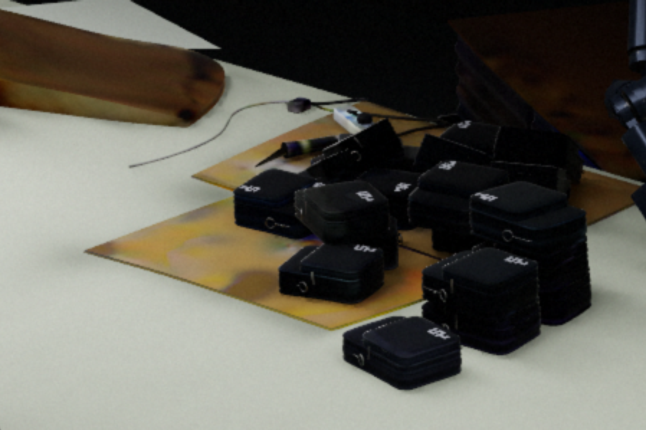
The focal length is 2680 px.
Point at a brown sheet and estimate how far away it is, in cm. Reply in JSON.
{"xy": [202, 235], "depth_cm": 504.4}
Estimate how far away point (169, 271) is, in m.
4.889
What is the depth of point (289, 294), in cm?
476.9
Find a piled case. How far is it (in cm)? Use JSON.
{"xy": [354, 148], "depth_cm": 509.9}
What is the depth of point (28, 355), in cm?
457.1
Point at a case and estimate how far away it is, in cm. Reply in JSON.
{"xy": [475, 278], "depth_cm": 450.1}
